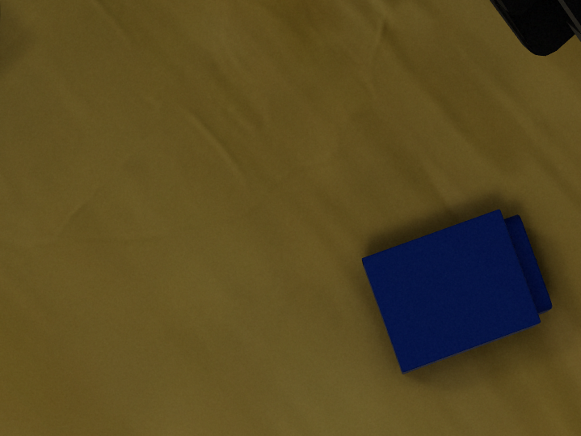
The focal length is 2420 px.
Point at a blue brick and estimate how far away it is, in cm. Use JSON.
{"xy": [433, 280], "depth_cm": 63.2}
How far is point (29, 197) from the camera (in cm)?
65.9
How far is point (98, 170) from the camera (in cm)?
66.1
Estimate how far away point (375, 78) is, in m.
0.665
